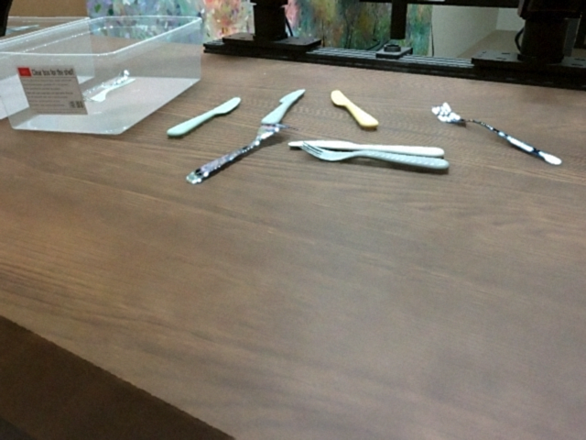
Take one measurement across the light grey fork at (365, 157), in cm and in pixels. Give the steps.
Physical size ≈ 15.4 cm
Opposite edges: (303, 150), (448, 168)
Apparent size = sqrt((448 - 303)^2 + (168 - 150)^2) = 146 px
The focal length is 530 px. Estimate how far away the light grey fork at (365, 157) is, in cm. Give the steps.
Distance = focal length * physical size / apparent size = 530 * 15.4 / 146 = 55.9 cm
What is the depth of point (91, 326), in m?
0.342
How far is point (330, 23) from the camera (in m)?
2.483
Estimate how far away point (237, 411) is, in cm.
27.9
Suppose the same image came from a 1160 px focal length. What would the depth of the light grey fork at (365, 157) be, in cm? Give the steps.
Distance = focal length * physical size / apparent size = 1160 * 15.4 / 146 = 122.4 cm
